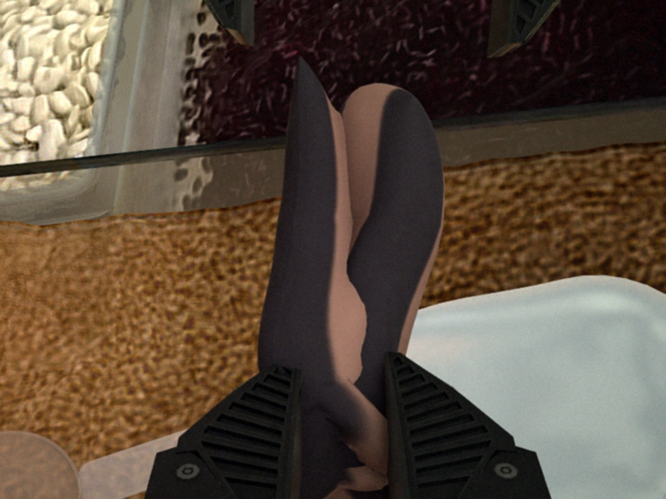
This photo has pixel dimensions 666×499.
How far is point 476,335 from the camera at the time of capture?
31.7cm

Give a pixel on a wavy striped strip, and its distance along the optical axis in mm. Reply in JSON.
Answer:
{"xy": [391, 224], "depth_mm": 192}

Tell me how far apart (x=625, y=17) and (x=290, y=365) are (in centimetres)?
36.1

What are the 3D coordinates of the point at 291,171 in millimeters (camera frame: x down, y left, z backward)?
(-23, 12, -204)

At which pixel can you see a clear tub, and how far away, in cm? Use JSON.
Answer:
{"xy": [124, 24], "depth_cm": 54.4}

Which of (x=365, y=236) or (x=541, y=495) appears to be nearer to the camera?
(x=541, y=495)

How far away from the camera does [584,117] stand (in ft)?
1.17

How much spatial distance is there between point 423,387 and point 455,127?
0.707 feet

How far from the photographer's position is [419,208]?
0.19 m

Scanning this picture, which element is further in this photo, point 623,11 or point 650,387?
point 623,11

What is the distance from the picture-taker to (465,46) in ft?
1.61

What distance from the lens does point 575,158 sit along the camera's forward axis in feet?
1.25

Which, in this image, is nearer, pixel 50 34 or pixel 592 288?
pixel 592 288

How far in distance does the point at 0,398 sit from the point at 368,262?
12.00 inches

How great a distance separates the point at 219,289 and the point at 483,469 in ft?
0.95

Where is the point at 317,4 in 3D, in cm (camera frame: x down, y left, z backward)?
(-21.8, 1.4, -63.1)

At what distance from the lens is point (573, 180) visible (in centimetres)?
37.5

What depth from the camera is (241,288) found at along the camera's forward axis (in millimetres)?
416

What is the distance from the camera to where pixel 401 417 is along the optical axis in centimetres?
16.3
